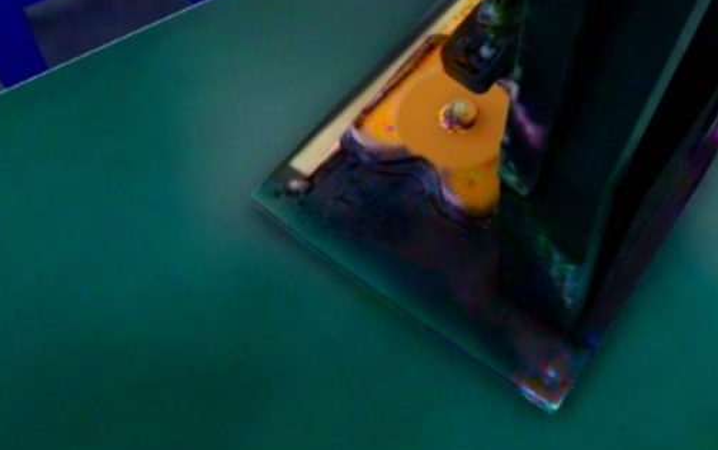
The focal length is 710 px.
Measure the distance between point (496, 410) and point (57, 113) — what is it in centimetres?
22.2

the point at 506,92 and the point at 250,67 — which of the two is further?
the point at 250,67

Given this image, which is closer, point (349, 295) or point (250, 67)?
point (349, 295)

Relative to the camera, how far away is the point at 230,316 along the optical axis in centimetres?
26.7

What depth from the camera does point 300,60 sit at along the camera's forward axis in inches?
12.43

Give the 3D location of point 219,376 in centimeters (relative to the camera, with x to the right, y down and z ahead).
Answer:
(-4.8, 5.2, 25.7)

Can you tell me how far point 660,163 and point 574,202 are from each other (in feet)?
0.08

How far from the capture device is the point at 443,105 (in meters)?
0.28

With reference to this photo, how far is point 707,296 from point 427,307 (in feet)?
0.33

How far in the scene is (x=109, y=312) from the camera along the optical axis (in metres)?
0.27

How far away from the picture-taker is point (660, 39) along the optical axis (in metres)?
0.11

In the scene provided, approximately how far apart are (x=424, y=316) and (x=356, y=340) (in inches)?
1.06

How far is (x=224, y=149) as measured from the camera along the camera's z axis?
300 mm

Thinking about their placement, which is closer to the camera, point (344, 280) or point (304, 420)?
point (304, 420)

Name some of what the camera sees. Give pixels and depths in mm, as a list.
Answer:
- red-handled hand press (508, 199): 187 mm

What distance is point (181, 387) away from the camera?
0.26 meters

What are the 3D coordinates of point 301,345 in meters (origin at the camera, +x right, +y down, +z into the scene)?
(-0.019, 0.042, 0.258)

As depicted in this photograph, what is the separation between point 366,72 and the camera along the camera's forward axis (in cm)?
30.8
